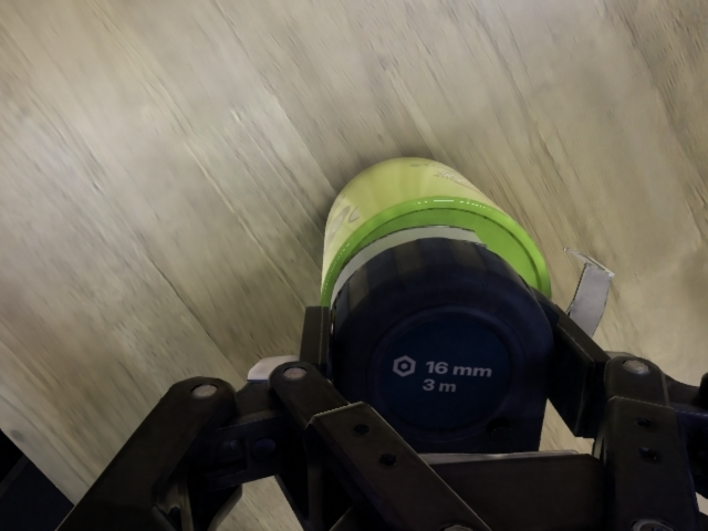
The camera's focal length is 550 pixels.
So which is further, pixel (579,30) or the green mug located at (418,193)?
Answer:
Pixel (579,30)
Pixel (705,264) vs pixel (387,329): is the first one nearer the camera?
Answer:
Nope
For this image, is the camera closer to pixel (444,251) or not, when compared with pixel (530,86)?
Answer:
Yep
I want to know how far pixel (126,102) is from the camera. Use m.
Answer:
~0.264 meters
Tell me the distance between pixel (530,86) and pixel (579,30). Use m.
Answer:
~0.032 meters
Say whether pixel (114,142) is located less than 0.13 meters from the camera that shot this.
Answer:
Nope
